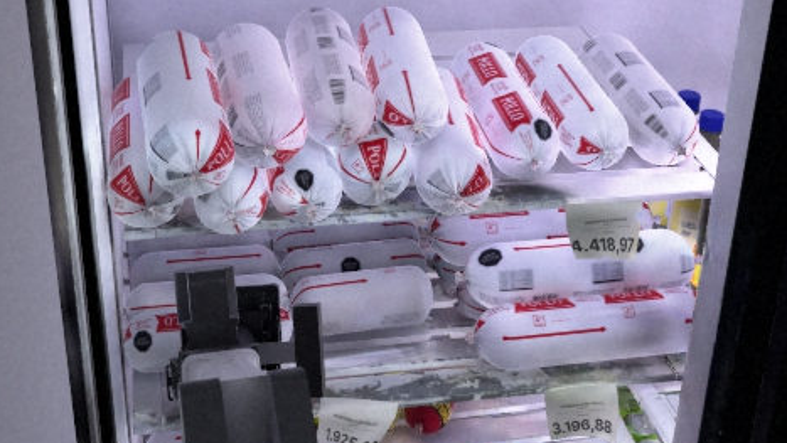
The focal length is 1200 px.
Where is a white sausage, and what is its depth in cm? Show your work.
Location: (204, 133)
Edges: (143, 118), (224, 108)
Size in pixels = √((224 − 143)² + (118 − 108)²) = 82 px
Real size ≈ 7.5 cm
Depth = focal length × real size / size in pixels = 1200 × 7.5 / 82 = 109.8 cm
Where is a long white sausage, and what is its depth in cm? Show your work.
Location: (546, 332)
Edges: (577, 296), (584, 361)
Size in pixels = √((584 − 577)² + (361 − 296)²) = 65 px
Real size ≈ 7.3 cm
Depth = focal length × real size / size in pixels = 1200 × 7.3 / 65 = 134.8 cm
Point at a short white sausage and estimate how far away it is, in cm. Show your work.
Location: (410, 298)
Edges: (362, 271), (369, 330)
Size in pixels = √((369 − 362)² + (330 − 271)²) = 59 px
Real size ≈ 6.9 cm
Depth = focal length × real size / size in pixels = 1200 × 6.9 / 59 = 140.3 cm
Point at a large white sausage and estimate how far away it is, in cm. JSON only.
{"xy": [319, 64], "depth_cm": 120.3}
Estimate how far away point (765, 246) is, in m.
1.217
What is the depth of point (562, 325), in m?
1.330
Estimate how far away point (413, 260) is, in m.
1.466
